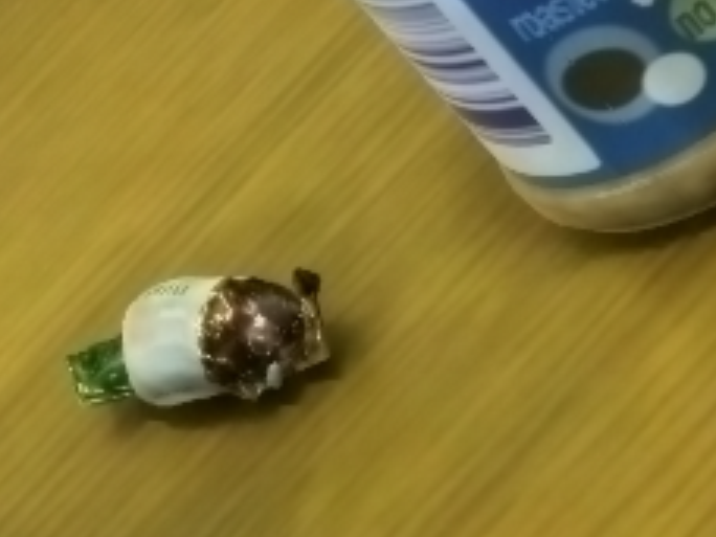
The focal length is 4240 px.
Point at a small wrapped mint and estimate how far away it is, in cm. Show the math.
Pixel: (268, 328)
Opposite edges: (191, 276), (201, 398)
Size in pixels = √((201 − 191)² + (398 − 276)²) = 122 px
Real size ≈ 1.8 cm
Distance = focal length × real size / size in pixels = 4240 × 1.8 / 122 = 62.6 cm
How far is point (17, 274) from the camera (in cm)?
71.0
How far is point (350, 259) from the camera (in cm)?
63.1
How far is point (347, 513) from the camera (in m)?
0.58
